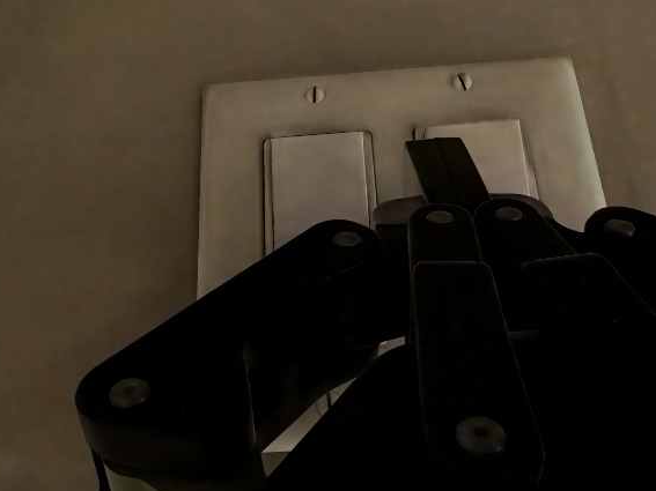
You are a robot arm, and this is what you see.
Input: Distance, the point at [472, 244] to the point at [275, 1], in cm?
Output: Best guess: 15.6 centimetres.
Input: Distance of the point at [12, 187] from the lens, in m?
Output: Maybe 0.217 metres.
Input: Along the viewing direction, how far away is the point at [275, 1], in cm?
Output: Roughly 24.0 centimetres.
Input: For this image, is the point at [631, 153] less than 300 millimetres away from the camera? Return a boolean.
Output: True
